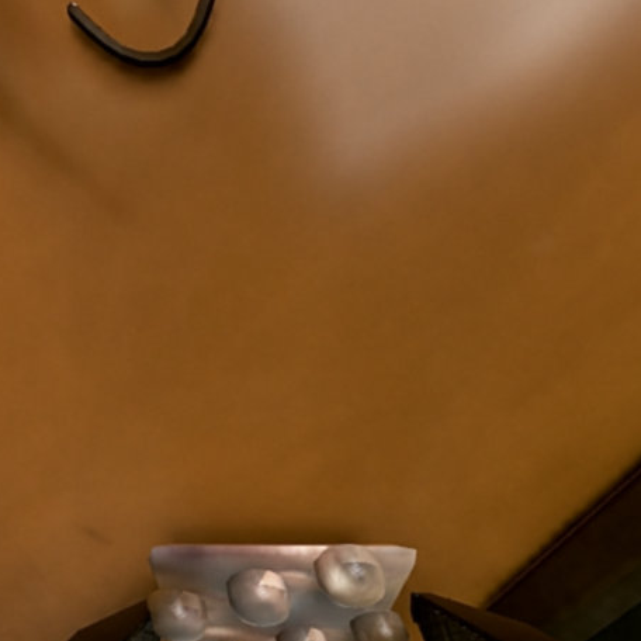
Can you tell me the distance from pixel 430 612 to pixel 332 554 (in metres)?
0.024

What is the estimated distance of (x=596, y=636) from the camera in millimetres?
63

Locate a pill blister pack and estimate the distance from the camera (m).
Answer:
(356, 582), 0.043 m

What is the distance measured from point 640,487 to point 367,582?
0.054m

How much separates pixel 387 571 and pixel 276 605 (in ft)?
0.060

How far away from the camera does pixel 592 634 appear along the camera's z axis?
0.207 ft

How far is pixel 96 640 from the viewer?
30 mm

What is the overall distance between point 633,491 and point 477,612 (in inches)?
1.48

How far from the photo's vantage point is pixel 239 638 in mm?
52

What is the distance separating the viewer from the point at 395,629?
2.09 inches

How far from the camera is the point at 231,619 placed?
0.049 m

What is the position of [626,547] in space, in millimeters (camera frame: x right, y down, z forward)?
(50, 42, 65)

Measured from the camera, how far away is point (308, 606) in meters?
0.051

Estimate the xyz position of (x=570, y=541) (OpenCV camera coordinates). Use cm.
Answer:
(4.6, 4.6, 7.2)

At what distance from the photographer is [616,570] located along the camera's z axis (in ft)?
0.211
